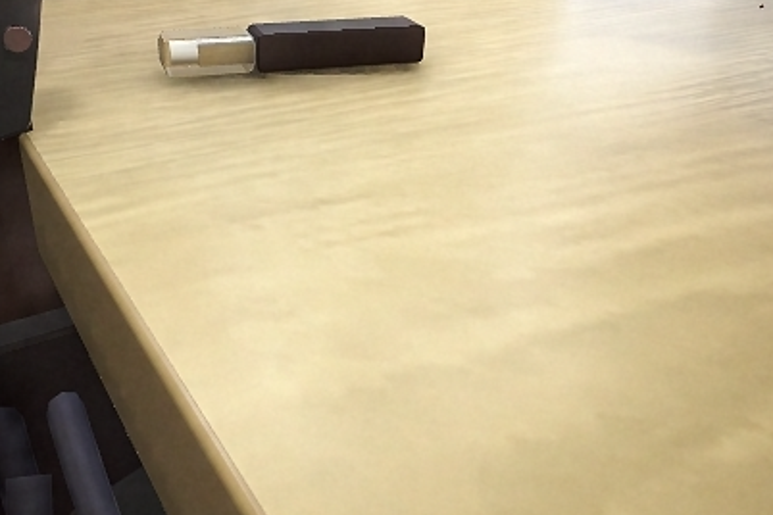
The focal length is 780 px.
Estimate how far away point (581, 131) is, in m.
0.149
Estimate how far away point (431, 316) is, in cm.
9.5
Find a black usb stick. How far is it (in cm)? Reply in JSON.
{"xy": [375, 41], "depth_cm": 18.2}
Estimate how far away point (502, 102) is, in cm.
16.4
